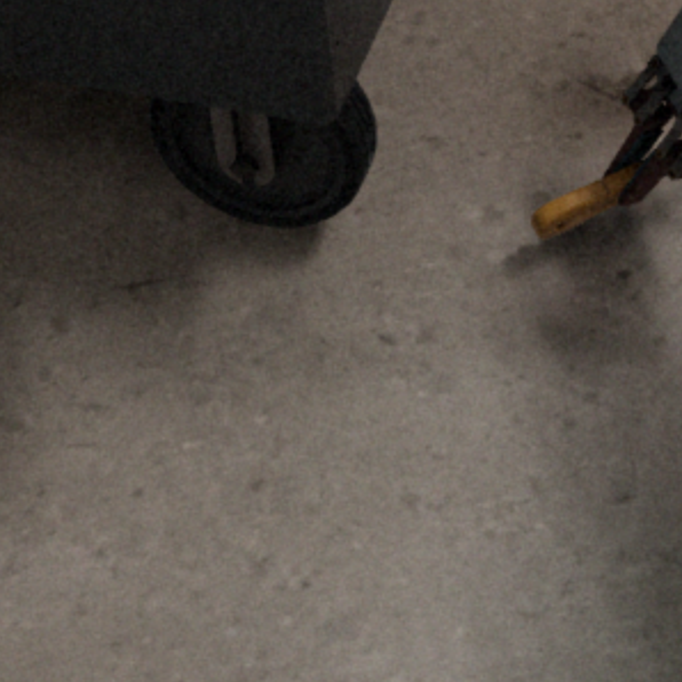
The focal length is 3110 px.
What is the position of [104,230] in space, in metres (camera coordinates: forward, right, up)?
(2.377, -0.180, 0.084)

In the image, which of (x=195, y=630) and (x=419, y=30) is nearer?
(x=195, y=630)

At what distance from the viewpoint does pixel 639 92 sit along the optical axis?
226.3 cm

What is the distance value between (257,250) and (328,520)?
0.906ft

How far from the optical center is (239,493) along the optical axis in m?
2.181

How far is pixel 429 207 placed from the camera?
2.363 metres

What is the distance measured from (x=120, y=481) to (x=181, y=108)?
0.285 metres

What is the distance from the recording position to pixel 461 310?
2285 mm

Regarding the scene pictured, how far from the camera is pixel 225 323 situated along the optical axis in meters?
2.297

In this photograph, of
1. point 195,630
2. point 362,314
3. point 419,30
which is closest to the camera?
point 195,630

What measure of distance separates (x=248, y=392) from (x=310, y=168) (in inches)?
6.82

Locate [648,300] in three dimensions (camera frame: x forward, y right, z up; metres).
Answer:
(2.275, 0.225, 0.029)

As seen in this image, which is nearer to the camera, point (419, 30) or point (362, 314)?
point (362, 314)

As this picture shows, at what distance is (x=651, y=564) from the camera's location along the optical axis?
2104 mm

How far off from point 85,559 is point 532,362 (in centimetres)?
35.3

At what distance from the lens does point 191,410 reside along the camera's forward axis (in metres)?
2.239

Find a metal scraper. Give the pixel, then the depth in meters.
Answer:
(545, 225), 2.273 meters

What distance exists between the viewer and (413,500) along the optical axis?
216.2 cm
